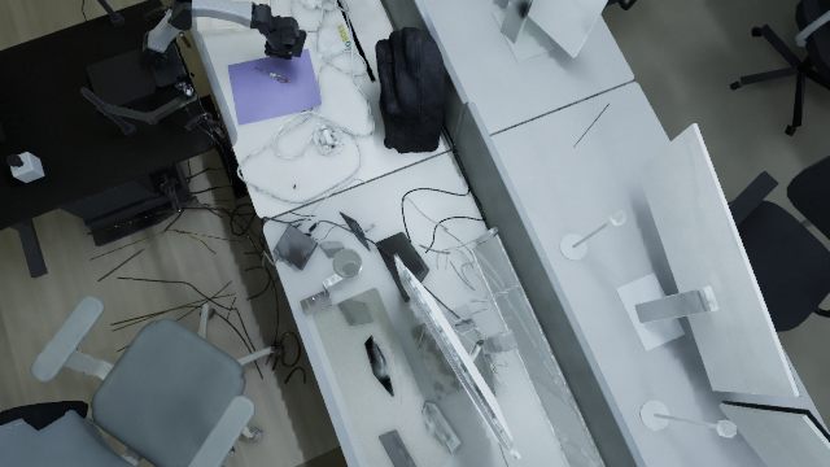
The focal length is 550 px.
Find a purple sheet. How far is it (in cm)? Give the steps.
Pixel: (249, 101)
Opposite edges: (232, 95), (314, 78)
Span in the image = √((314 − 232)² + (95 − 78)²) = 84 px
Real span ≈ 32.2 cm
Distance = focal length × real span / span in the image = 550 × 32.2 / 84 = 210.8 cm
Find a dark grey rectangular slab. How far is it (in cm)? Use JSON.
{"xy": [401, 457], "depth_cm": 183.1}
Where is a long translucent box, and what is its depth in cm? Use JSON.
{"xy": [498, 274], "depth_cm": 194.1}
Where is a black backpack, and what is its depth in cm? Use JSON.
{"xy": [398, 66], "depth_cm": 171.2}
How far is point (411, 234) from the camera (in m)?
2.017
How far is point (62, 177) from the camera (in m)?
2.004
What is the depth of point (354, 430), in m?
1.857
